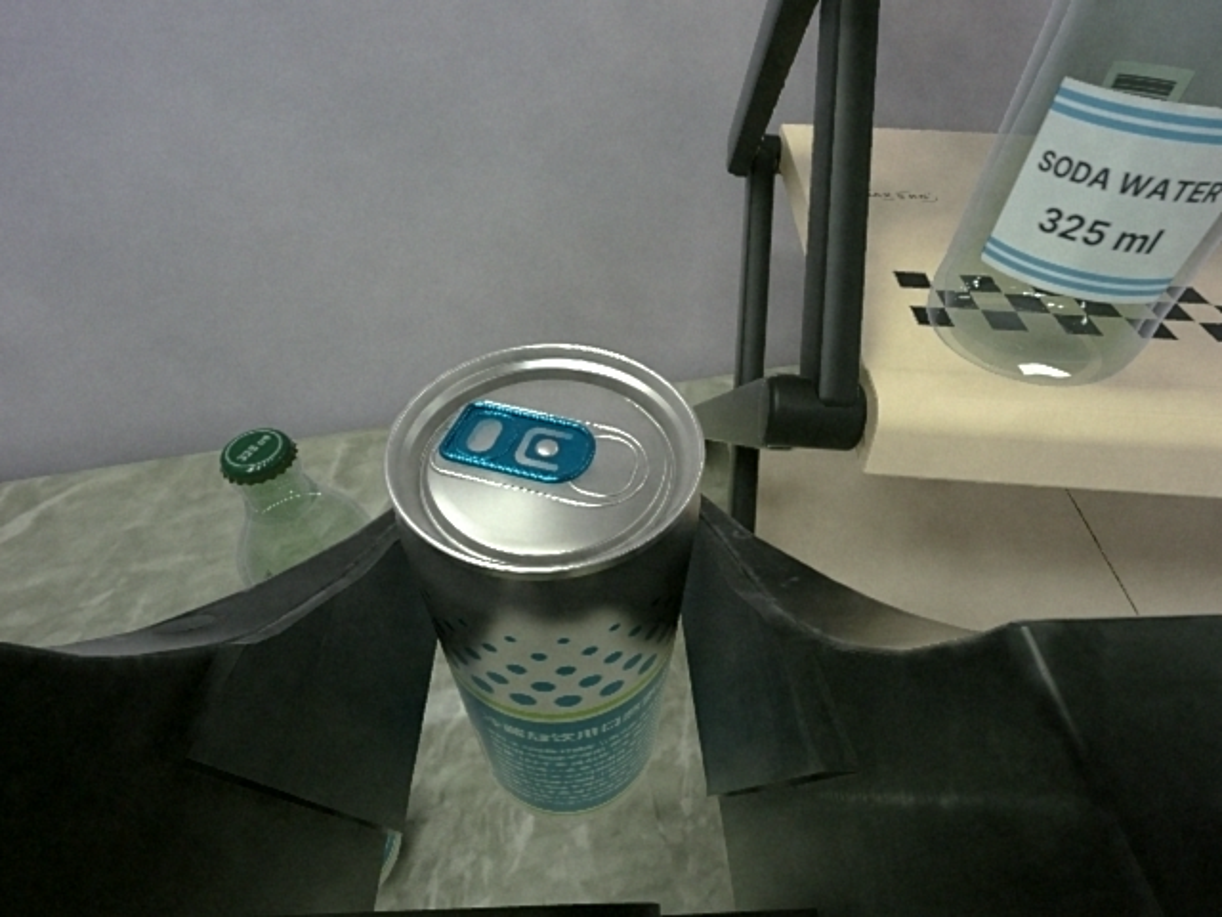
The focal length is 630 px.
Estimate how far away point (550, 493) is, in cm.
9.8
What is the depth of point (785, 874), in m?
0.076
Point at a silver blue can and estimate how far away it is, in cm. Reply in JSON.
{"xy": [560, 579], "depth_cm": 8.9}
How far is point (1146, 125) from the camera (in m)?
0.138
